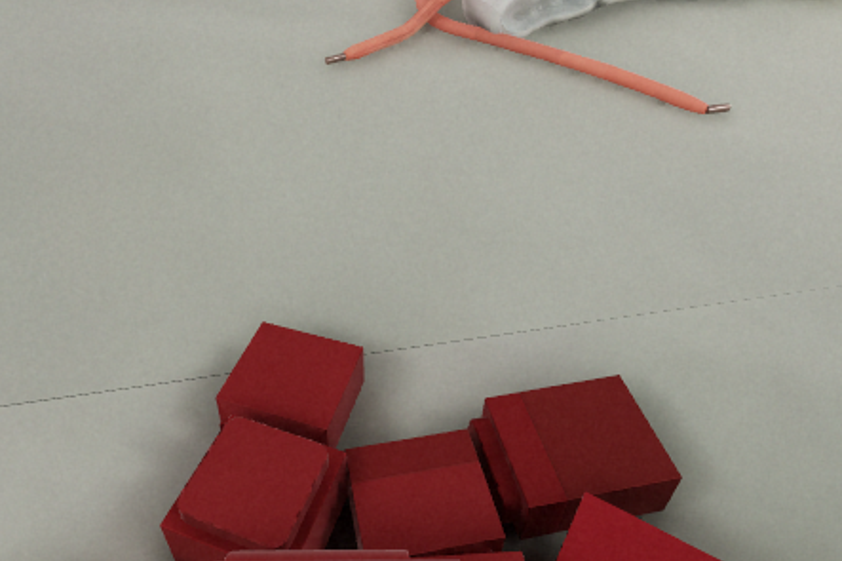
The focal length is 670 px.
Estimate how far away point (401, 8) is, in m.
0.420
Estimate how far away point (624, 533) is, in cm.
14.0
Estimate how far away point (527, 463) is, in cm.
16.2
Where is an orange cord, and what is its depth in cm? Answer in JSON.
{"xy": [523, 44], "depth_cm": 36.5}
